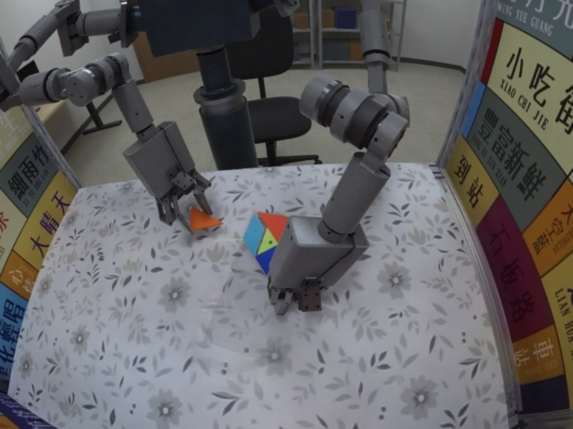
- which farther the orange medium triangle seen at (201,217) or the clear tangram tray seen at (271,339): the orange medium triangle
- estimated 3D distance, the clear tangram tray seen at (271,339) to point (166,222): 10.8 inches
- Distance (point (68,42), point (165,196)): 23.6 inches
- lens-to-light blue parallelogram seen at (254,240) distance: 20.8 inches
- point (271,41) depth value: 48.8 inches
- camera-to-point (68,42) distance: 17.5 inches
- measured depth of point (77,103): 9.6 inches
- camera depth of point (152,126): 14.3 inches
